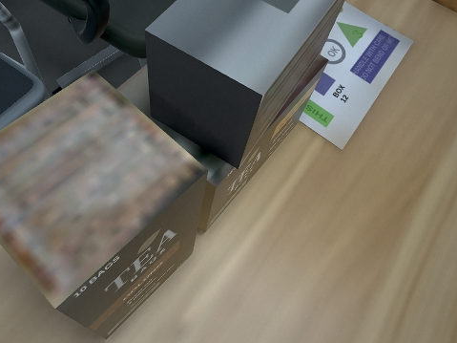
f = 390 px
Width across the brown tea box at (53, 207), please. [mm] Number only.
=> 91
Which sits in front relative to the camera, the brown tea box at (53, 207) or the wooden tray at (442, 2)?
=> brown tea box
